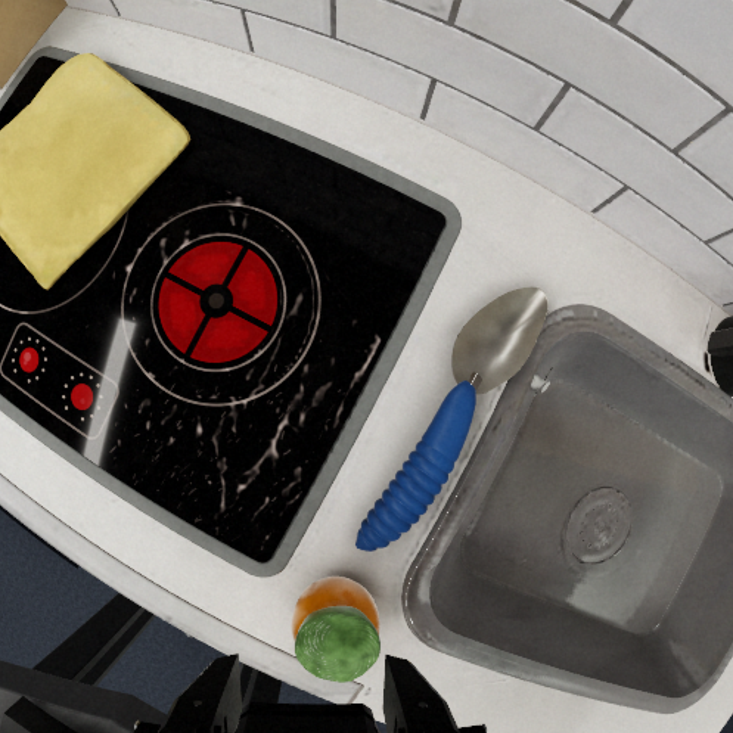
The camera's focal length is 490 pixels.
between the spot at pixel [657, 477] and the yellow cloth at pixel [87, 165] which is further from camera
The spot at pixel [657, 477]

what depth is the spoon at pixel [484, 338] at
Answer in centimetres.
About 22.2 cm

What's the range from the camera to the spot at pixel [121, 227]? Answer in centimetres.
About 21.3 cm

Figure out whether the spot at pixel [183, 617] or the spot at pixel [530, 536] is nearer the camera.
The spot at pixel [183, 617]

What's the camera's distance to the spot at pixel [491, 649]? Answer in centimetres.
About 21.5 cm

